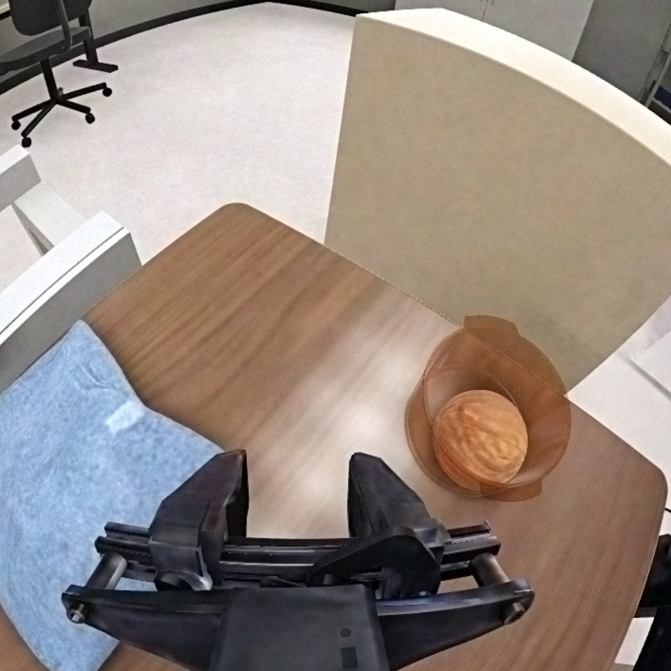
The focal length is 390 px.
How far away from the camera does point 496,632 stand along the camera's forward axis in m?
0.14

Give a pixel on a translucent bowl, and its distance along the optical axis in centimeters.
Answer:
[460,364], 22.1 centimeters

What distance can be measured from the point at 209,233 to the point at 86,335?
0.11 m

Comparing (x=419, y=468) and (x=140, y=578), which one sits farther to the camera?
(x=419, y=468)

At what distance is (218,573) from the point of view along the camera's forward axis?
75 millimetres

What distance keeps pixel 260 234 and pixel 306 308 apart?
0.232ft

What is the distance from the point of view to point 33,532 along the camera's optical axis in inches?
4.74

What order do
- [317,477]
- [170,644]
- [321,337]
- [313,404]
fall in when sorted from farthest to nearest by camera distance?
[321,337], [313,404], [317,477], [170,644]

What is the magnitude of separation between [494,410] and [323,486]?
0.09m

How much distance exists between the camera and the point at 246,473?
0.12 metres

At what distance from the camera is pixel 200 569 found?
70mm

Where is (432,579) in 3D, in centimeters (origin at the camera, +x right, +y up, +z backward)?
(2.2, -5.2, -7.0)

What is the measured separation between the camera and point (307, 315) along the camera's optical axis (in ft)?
0.76

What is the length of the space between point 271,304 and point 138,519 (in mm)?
143

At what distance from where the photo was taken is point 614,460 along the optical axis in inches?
8.00

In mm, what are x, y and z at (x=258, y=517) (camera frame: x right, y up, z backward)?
(-35, -86, -166)

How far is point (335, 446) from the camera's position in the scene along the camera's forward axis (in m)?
0.19

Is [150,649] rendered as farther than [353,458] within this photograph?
No
